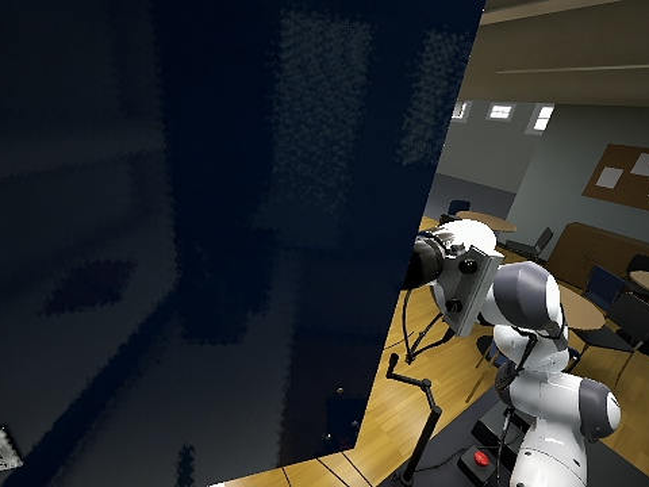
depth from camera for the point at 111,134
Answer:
Roughly 181 mm.
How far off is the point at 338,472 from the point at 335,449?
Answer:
I get 1618 mm.
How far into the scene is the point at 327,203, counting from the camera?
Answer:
Somewhere near 250 mm.
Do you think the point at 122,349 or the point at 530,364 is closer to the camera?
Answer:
The point at 122,349 is in front.
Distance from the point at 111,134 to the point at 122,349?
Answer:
~189 mm
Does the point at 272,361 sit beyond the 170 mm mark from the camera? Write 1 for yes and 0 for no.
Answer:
1
